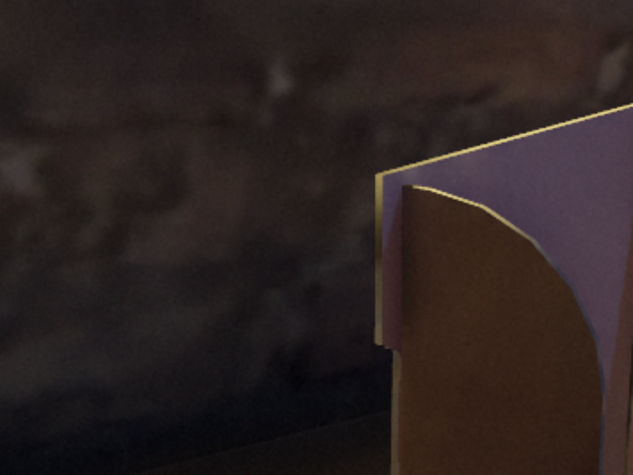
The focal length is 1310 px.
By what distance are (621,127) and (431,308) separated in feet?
0.10

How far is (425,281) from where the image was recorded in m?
0.08

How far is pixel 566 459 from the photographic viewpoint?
0.07m

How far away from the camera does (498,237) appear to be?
2.88 inches

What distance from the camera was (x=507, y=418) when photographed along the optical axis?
0.247ft

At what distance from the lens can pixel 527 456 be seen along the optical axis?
0.246ft

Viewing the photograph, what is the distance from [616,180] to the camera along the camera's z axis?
0.323 ft

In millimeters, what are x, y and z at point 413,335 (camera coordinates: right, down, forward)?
(6, 6, 78)

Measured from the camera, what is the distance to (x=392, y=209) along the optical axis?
0.248ft

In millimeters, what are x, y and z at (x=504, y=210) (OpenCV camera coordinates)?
(12, -2, 86)

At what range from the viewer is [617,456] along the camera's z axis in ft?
0.35

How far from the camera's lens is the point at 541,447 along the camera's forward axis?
0.244 ft

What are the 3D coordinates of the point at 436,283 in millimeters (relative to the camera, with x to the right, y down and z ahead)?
(7, 3, 76)

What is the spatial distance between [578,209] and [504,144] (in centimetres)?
1.3

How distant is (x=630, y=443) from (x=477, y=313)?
41 millimetres
